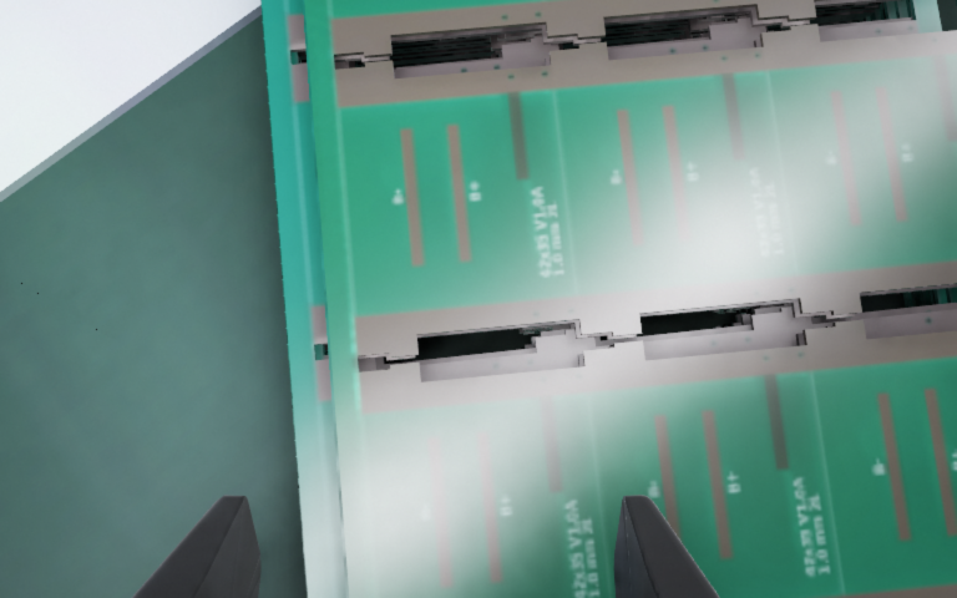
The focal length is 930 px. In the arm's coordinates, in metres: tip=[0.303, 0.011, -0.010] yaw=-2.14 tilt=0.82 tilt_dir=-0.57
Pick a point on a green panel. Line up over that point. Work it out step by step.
Green panel: pixel (298, 288)
Going straight down, the gripper lands at: (443, 511)
Error right in the picture ≈ -0.023 m
Error up in the picture ≈ 0.035 m
Picture right, in the arm's axes = (cos(yaw), sin(yaw)) = (cos(-2.14), sin(-2.14)) = (-0.539, -0.842)
Picture up, in the arm's axes = (-sin(yaw), cos(yaw)) = (0.842, -0.539)
Move = error right × picture right + error up × picture up = -0.023 × (-0.539, -0.842) + 0.035 × (0.842, -0.539) = (0.042, 0.001) m
Goal = tip + move = (0.303, 0.011) + (0.042, 0.001) = (0.345, 0.012) m
Distance to move = √(0.042² + 0.001²) = 0.042 m
Lined up to begin with (within 0.02 m)? 0.042 ≥ 0.02, so no
